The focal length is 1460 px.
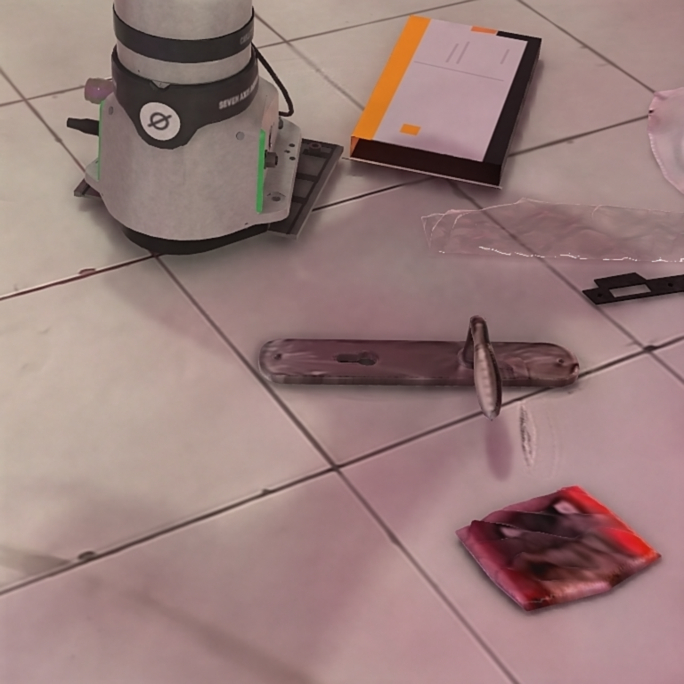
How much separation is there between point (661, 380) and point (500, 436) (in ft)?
0.518

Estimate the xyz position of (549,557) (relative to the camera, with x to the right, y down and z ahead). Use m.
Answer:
(0.143, 0.149, 1.011)

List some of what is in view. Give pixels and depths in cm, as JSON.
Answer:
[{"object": "clear plastic sleeve", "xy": [521, 228], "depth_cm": 133.5}, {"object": "red packet", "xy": [574, 540], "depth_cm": 102.5}, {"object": "black strike plate", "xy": [625, 280], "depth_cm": 128.6}]

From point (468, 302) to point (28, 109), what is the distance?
0.508 metres

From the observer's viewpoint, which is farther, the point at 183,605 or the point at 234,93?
the point at 234,93

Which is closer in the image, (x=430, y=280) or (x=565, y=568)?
(x=565, y=568)

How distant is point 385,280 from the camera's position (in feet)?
4.166

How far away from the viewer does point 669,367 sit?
1200 millimetres

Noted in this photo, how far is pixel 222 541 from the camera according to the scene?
1.017m

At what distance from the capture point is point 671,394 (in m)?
1.172

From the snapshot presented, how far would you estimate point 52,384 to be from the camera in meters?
1.135

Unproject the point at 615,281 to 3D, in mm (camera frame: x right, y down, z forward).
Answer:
(240, -53, 1283)

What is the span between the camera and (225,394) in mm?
1138

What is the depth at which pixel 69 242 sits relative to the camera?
1.284 metres

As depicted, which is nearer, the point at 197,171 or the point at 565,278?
the point at 197,171

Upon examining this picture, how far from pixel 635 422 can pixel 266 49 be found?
0.663 meters

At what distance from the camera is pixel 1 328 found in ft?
3.888

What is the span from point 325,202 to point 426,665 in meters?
0.541
